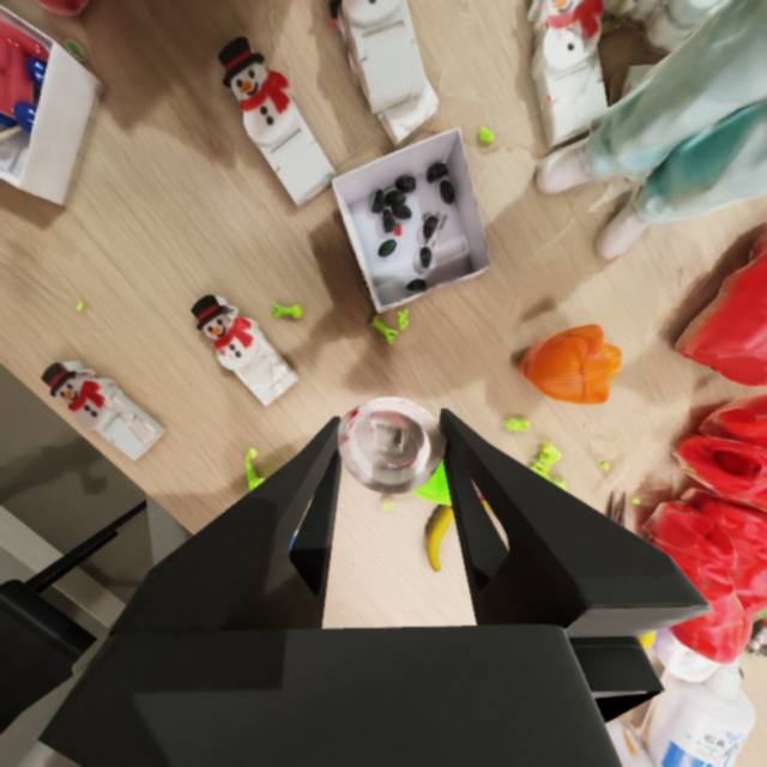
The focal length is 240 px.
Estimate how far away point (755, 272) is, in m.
0.147
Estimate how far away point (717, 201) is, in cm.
11.3
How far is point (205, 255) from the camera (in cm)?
16.5
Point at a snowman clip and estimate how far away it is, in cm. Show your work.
Position in the image: (394, 50)
Edge pixels: (356, 57), (416, 42)
Size in pixels = sqrt((416 - 356)^2 + (57 - 42)^2) = 62 px
True size: about 3.2 cm
Distance = focal length * true size / size in pixels = 240 * 3.2 / 62 = 12.4 cm
